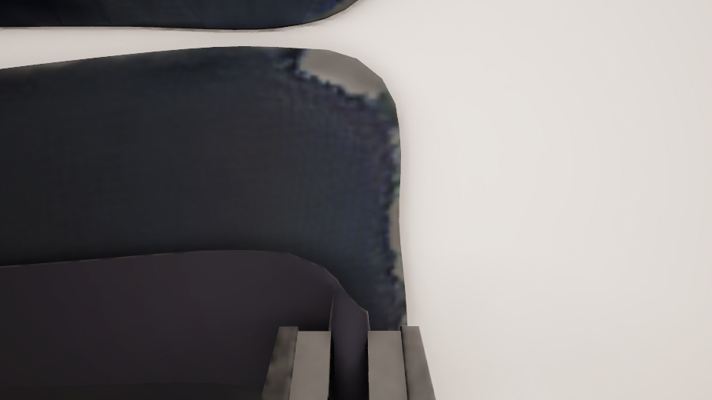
The point at (x=553, y=107) appears at a camera distance of 16.0cm.
The camera sees the point at (x=576, y=133) at a depth of 16.1cm.
The direct distance between the point at (x=2, y=221) and the point at (x=576, y=133) works out to 18.5cm.
The distance between the lens and the point at (x=601, y=341) is 17.2cm.
The camera sees the point at (x=476, y=264) at a depth of 16.8cm.
The camera sees the point at (x=404, y=79) at a depth of 15.9cm.
The straight-line distance between the point at (x=601, y=341) and the point at (x=404, y=79) is 12.4cm.
From where the picture was taken, the point at (x=2, y=221) is about 13.0cm away.
